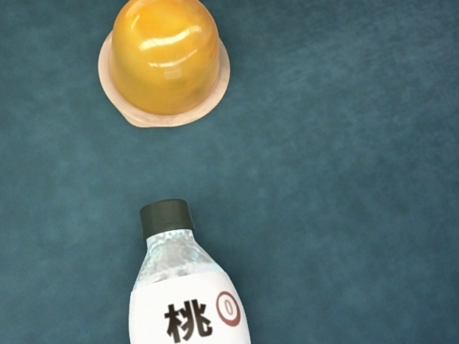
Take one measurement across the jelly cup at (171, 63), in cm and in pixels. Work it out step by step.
Physical size ≈ 9.2 cm
Opposite edges: (98, 63), (229, 63)
Size in the image = 229 − 98 = 131 px
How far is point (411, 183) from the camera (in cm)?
35.7
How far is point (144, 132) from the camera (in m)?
0.35
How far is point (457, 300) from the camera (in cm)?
33.8
